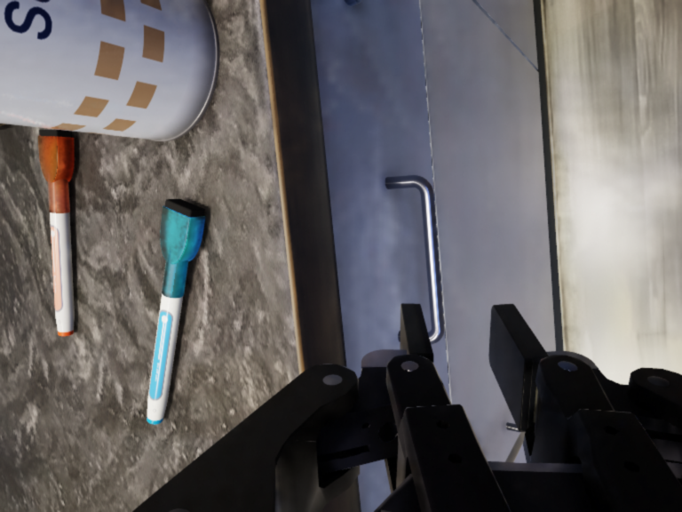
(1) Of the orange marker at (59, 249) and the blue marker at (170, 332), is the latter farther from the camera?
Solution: No
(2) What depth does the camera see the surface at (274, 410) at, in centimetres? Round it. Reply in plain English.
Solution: The surface at (274, 410) sits 10 centimetres from the camera.
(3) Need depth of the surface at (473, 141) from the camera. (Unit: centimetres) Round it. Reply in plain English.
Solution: Looking through the camera, the surface at (473, 141) is about 49 centimetres away.
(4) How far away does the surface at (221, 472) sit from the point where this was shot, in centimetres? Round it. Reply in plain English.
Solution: The depth of the surface at (221, 472) is 9 centimetres.
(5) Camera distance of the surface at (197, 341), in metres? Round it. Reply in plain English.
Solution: The camera is separated from the surface at (197, 341) by 0.25 metres.
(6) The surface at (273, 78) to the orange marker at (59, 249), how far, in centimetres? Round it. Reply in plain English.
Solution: The surface at (273, 78) and the orange marker at (59, 249) are 17 centimetres apart.
